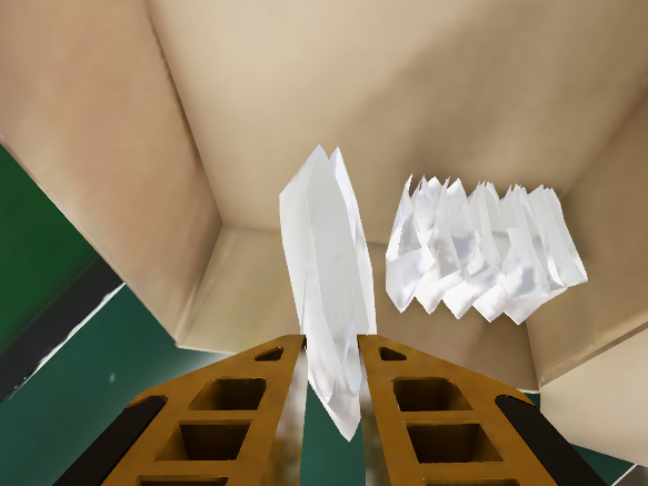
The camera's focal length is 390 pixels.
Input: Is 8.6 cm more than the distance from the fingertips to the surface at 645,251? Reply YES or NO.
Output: NO
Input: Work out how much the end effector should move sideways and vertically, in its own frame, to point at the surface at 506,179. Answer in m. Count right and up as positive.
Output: [0.117, -0.028]
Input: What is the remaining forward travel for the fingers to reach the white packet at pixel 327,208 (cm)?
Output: 3.2
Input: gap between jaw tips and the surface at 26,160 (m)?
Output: 0.127
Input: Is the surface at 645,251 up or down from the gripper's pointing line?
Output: down
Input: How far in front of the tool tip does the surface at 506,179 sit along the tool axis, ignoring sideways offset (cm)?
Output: 17.3
